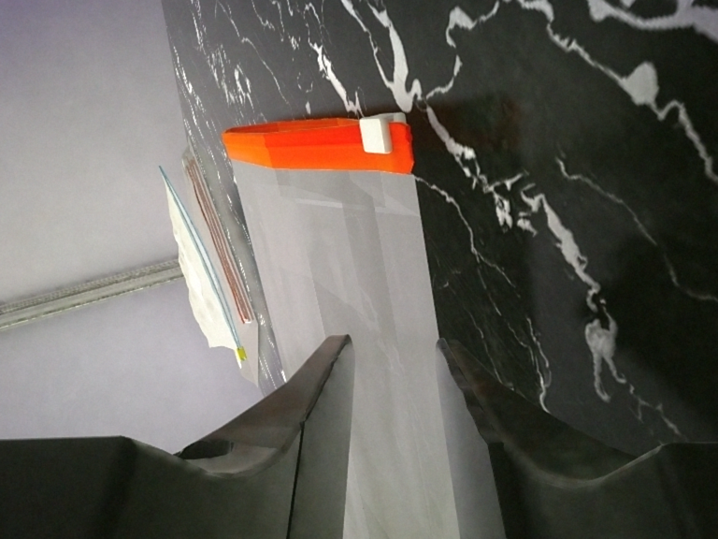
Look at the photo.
**Question:** State the distance between the gripper fingertips and pixel <283, 5>. [cm] Roughly is fine.
**Answer:** 19 centimetres

**Question:** Please report the left/right offset of pixel <624, 67> from the gripper. [cm] Roughly is fine.
**Answer:** 4 centimetres to the right

**Question:** What depth would a depth sensor at the camera report for pixel <624, 67> in cm? Roughly is fine.
**Answer:** 10 centimetres

**Question:** Need to know: does aligning with pixel <351, 96> require a leftward move of the jaws? Return a boolean.
**Answer:** True

